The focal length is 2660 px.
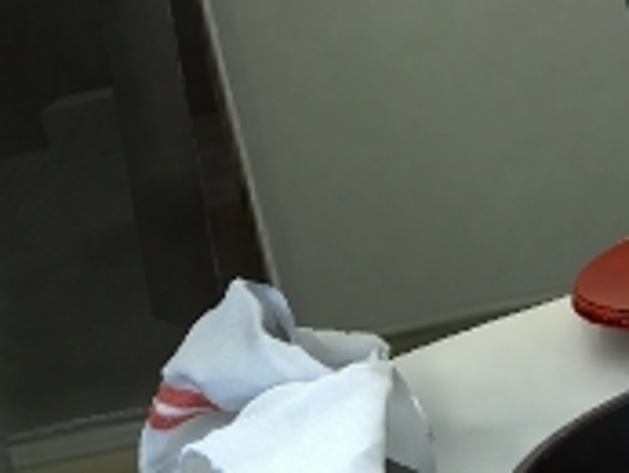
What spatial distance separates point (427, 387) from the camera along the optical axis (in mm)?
1417

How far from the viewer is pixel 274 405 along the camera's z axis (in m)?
1.16

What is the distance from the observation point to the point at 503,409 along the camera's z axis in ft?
4.39

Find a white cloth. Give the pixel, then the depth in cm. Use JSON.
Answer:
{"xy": [274, 442], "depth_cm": 113.2}

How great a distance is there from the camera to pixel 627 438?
3.525 feet

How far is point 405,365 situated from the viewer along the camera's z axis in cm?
147.5

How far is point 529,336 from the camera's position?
1472 millimetres

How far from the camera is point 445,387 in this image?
4.619 feet
